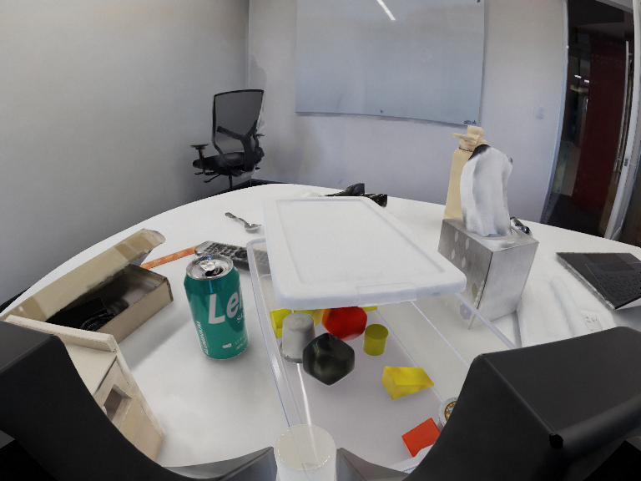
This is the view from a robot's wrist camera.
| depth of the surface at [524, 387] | 1.4 cm |
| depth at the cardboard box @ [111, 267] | 34.6 cm |
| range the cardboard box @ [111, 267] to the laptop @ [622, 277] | 98.0 cm |
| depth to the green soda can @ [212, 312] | 32.2 cm |
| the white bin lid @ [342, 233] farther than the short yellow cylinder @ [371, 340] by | 6.2 cm |
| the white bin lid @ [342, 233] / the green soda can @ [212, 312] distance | 19.8 cm |
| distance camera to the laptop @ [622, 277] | 49.2 cm |
